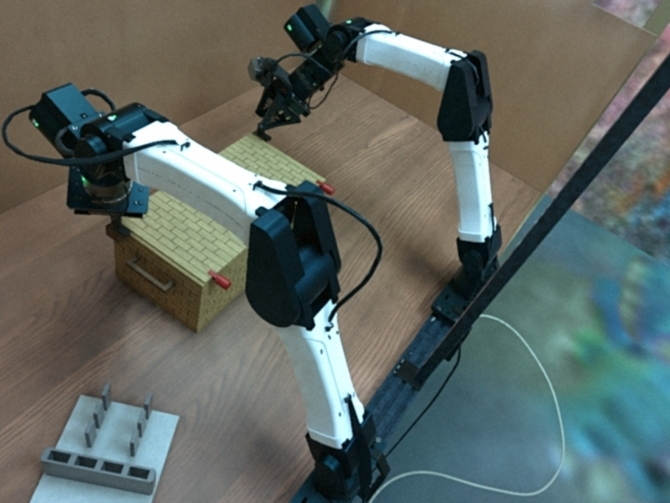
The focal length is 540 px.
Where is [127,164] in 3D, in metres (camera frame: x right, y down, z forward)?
(-0.220, -0.092, 0.575)

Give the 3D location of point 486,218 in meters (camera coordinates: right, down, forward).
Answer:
(0.275, -0.059, 0.985)

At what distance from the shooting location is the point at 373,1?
146.5 centimetres

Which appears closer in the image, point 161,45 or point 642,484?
point 161,45

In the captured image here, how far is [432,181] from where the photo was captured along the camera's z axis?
139.8cm

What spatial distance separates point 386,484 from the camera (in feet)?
5.24

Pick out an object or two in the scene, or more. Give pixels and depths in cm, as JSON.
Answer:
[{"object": "dish drainer", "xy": [97, 445], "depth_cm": 76.3}]

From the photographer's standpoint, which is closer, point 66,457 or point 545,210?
point 545,210

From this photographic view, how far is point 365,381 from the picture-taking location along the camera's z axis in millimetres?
953

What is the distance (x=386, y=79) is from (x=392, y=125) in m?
0.15

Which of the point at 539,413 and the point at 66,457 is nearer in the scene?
the point at 66,457

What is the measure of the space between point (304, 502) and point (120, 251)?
49.7 centimetres

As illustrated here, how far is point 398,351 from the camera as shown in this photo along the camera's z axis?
1014 millimetres

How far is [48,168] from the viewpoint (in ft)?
3.37

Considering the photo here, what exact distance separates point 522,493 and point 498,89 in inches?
47.82

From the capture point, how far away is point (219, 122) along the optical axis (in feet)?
4.37

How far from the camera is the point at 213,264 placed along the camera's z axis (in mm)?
858

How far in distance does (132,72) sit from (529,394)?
1660 millimetres
